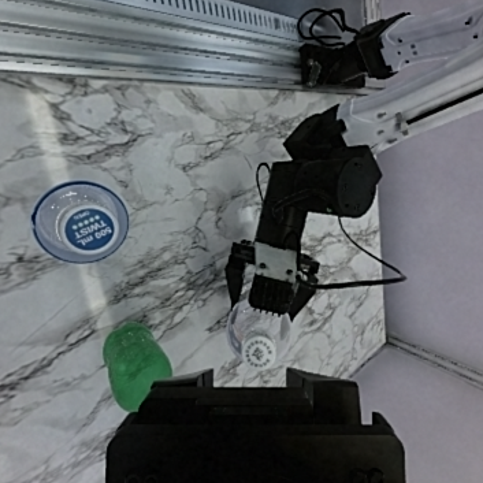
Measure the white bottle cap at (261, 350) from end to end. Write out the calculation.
Real size ~ 2.8 cm
Endpoints: (242, 350), (275, 350)
Apparent size = 275 - 242 = 33 px
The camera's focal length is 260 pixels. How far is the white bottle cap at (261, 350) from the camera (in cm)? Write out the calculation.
Depth = focal length * real size / apparent size = 260 * 2.8 / 33 = 22.1 cm
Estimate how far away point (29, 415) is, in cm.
31.1
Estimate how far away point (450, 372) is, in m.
0.703
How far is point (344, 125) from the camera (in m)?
0.290
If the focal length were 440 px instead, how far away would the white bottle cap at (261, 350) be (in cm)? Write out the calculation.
Depth = focal length * real size / apparent size = 440 * 2.8 / 33 = 37.3 cm
